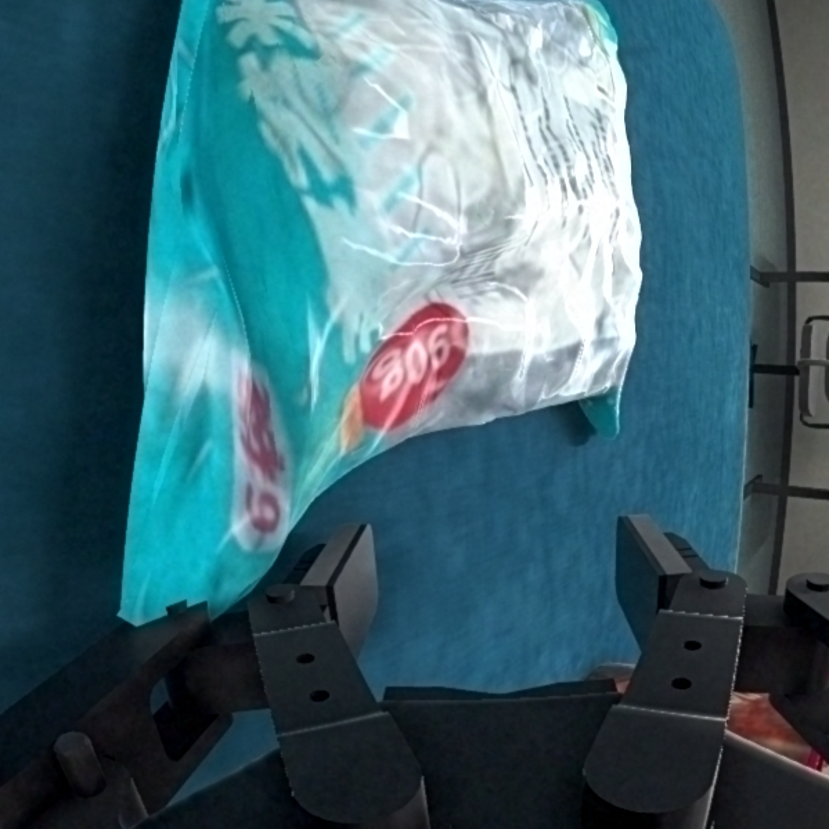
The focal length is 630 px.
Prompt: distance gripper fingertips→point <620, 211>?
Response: That's about 0.110m.

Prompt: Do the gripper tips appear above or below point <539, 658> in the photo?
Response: The gripper tips appear above point <539, 658> in the photo.

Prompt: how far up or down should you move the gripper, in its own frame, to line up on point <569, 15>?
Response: You'd move 0.152m up.

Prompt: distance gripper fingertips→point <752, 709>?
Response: That's about 0.157m.

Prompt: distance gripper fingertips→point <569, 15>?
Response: That's about 0.162m.

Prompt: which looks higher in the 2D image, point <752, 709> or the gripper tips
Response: In the 2D image, the gripper tips appear higher than point <752, 709>.

